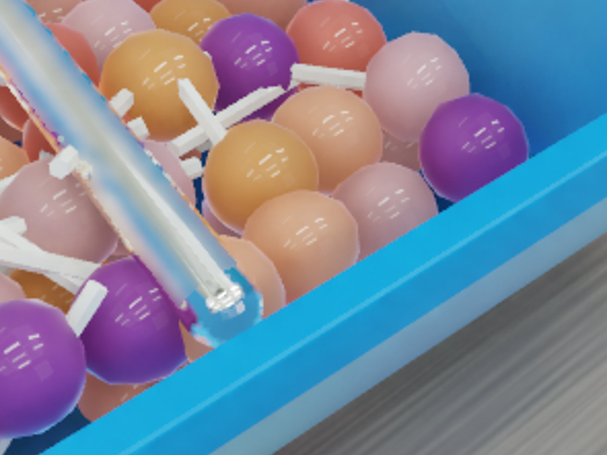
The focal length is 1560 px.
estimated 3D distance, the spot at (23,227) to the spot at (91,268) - 1 centimeter.
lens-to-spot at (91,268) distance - 19 centimeters.
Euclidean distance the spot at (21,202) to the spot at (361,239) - 4 centimeters.
